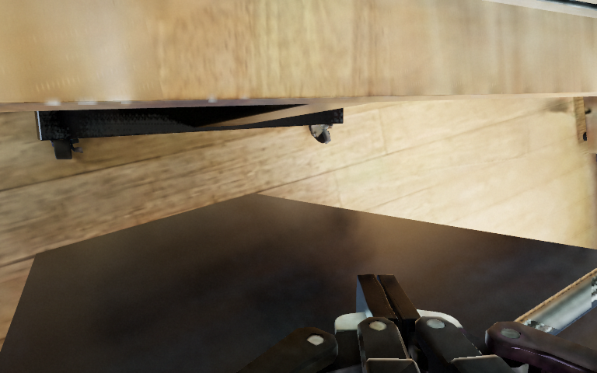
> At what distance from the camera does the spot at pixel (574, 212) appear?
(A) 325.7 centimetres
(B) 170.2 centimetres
B
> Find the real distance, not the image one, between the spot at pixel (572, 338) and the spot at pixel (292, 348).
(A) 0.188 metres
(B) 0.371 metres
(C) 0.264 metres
A
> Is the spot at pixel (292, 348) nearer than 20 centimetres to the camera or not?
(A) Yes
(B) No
A
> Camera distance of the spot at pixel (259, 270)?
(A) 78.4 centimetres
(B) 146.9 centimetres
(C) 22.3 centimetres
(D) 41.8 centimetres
D
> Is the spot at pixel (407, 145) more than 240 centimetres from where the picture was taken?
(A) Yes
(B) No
B
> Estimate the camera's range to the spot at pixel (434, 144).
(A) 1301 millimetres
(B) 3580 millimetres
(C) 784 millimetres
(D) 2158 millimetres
A
